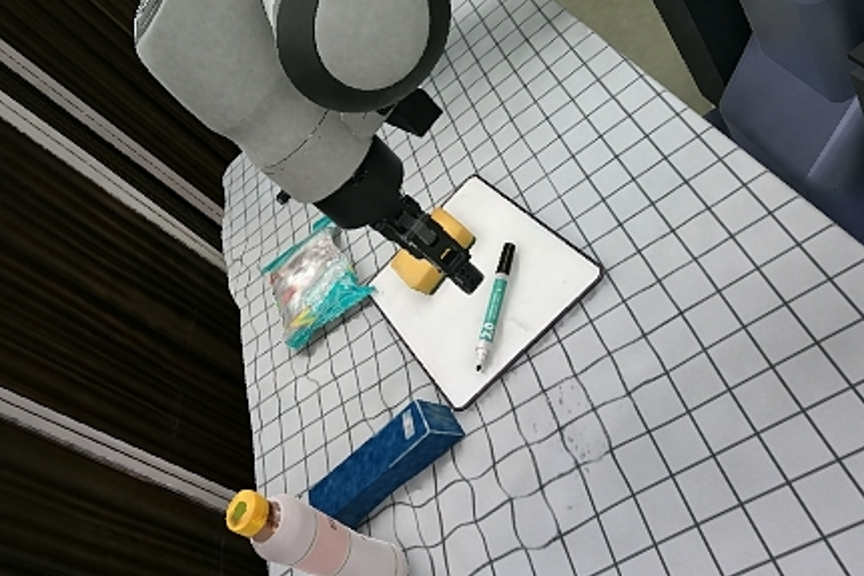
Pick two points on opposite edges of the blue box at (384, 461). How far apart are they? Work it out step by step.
True size ≈ 6.3 cm
Edges: (367, 441), (402, 483)
Size in the image = √((402 − 367)² + (483 − 441)²) = 55 px
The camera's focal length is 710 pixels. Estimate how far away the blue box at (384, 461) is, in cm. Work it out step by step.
Distance = focal length × true size ÷ size in the image = 710 × 6.3 ÷ 55 = 81.3 cm
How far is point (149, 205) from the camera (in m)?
1.430
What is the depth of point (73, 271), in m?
1.363
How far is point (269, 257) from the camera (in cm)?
127.3
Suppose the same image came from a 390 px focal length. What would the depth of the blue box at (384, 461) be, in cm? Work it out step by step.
Distance = focal length × true size ÷ size in the image = 390 × 6.3 ÷ 55 = 44.7 cm
